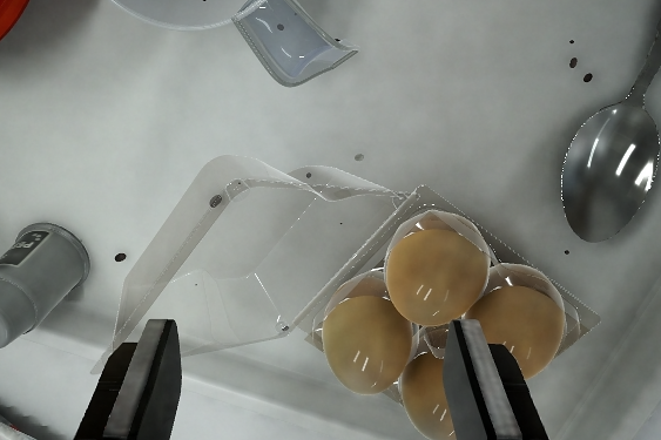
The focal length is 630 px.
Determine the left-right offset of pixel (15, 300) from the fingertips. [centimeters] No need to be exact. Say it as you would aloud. left: fifteen centimetres
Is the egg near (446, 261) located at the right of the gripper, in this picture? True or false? true
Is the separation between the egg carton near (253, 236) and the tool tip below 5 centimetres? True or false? false
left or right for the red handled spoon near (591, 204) right
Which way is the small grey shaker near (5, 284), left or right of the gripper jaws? left
